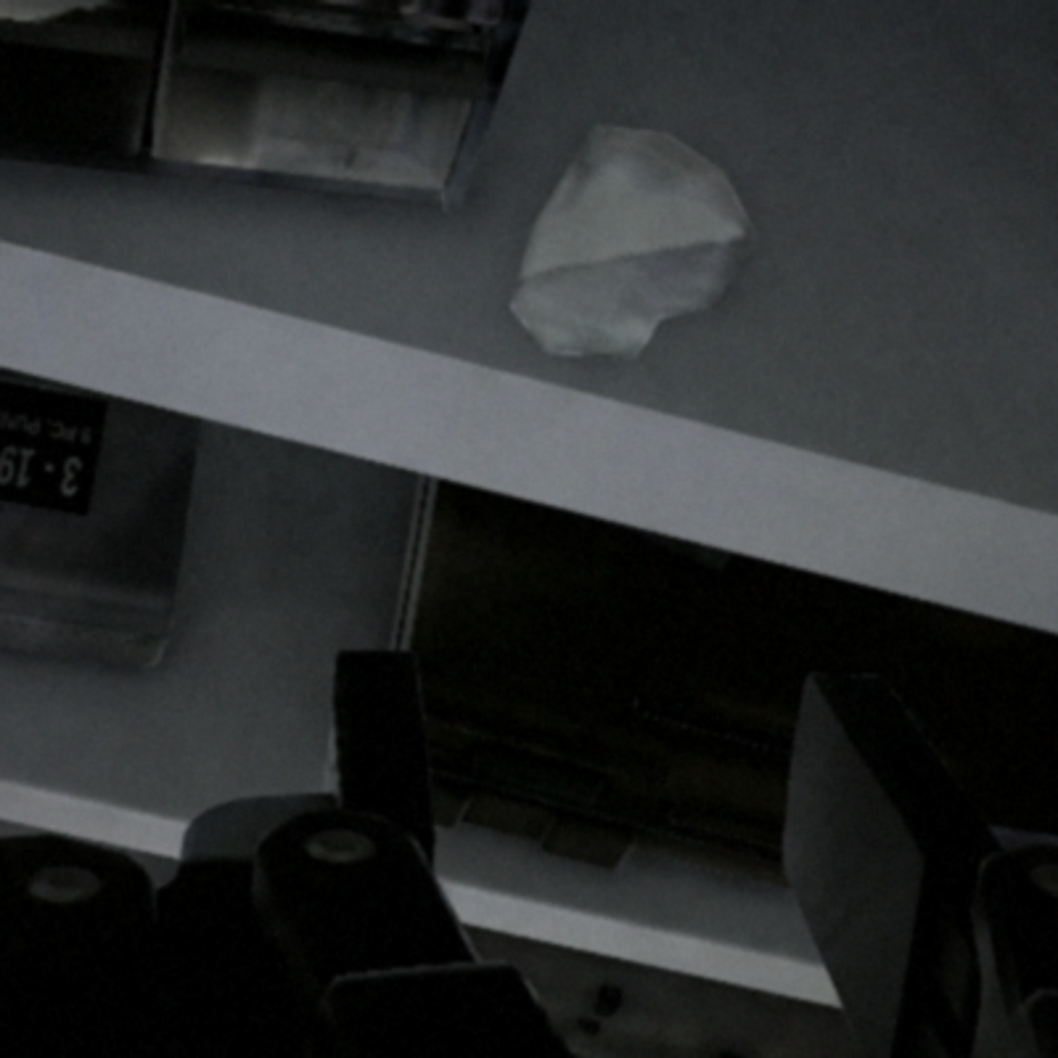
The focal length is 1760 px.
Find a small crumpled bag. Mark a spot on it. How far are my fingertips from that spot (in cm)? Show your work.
Where the fingertips would meet: at (600, 753), depth ≈ 17.0 cm
Small crumpled bag: at (651, 231), depth ≈ 42.2 cm
Ahead = object depth - fingertip depth = 42.2 - 17.0 = 25.2 cm
Right of the fingertips ≈ 4.2 cm
Down from the fingertips ≈ -9.3 cm
Distance = √(ahead² + right² + down²) = √(25.2² + 4.2² + (-9.3)²) = 27.2 cm
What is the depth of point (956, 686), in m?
0.61
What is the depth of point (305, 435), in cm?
40.7
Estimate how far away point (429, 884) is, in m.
0.12
